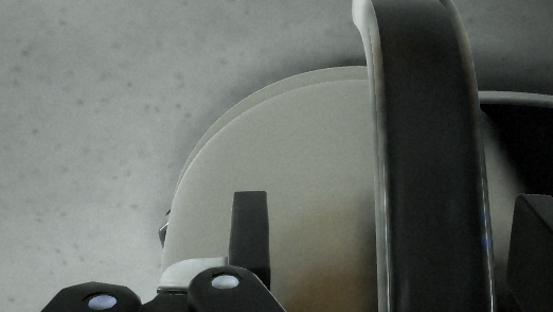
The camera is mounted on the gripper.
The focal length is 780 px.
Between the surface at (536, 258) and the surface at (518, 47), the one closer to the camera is the surface at (536, 258).
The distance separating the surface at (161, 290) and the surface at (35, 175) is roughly twenty-three centimetres.
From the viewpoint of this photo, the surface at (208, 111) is thirty-three centimetres away.
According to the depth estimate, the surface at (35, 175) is thirty-four centimetres from the camera.
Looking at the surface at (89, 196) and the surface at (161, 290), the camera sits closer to the surface at (161, 290).
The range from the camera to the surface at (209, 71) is thirty-two centimetres.
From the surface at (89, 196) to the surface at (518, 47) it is nineteen centimetres.
